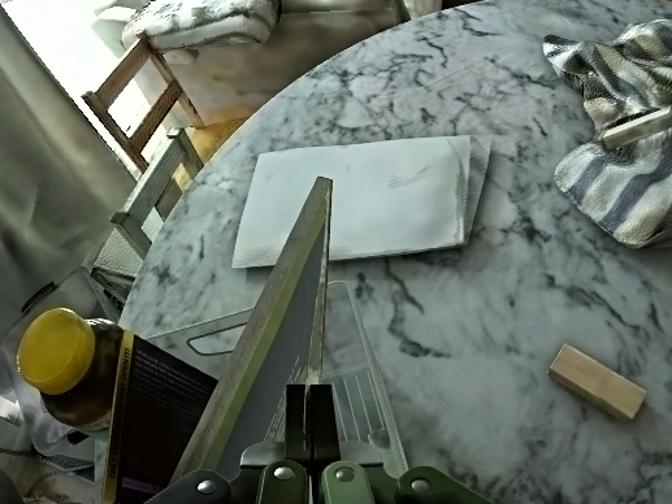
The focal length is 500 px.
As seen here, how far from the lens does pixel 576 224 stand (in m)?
0.423

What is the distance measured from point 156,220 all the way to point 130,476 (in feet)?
3.469

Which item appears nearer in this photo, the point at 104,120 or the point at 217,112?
the point at 104,120

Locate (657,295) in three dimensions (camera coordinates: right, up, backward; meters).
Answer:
(0.272, -0.042, -0.365)

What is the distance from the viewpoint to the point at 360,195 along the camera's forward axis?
1.572 ft

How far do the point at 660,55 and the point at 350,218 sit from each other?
41.9cm

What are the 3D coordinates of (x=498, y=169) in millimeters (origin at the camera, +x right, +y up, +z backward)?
(163, 80, -478)

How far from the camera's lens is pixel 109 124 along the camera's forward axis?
1.118 m

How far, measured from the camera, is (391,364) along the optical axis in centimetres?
39.3

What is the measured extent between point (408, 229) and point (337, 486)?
0.344 m

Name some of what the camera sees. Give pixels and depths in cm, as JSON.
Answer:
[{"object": "wooden block", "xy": [567, 368], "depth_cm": 34.1}, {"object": "crumpled striped cloth", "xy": [649, 174], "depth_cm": 39.2}, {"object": "small rectangular block", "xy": [647, 121], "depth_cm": 39.7}]

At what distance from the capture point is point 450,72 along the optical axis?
1.894 ft

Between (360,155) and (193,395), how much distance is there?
300 millimetres

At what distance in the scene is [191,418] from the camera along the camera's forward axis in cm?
30.5

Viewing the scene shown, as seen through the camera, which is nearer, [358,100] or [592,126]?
[592,126]

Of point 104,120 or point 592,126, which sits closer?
point 592,126

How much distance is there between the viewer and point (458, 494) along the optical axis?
112 millimetres

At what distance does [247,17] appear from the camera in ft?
3.557
